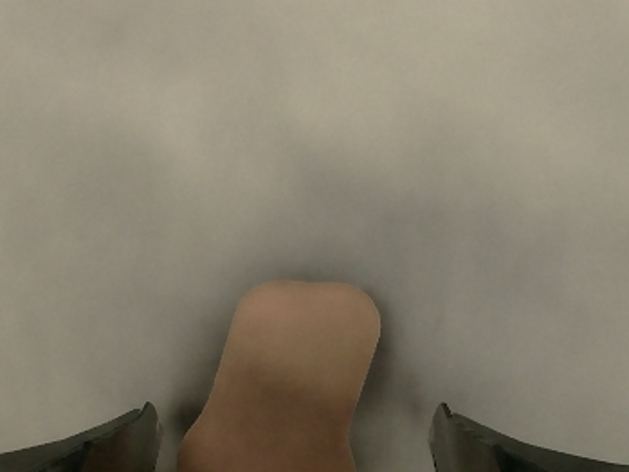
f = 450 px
[INFO] camera range to the spot at pixel x=63, y=182 (centimetres): 12
[INFO] camera range to the spot at pixel x=523, y=301 (centimetres): 13
[INFO] camera range to the spot at pixel x=537, y=161 (centimetres): 13
[INFO] camera range to the spot at pixel x=280, y=310 (centimetres): 10
[INFO] camera range to the spot at pixel x=227, y=463 (centimetres): 10
[INFO] camera range to the spot at pixel x=507, y=424 (centimetres): 13
[INFO] measured depth of the spot at pixel x=518, y=343 (centimetres): 13
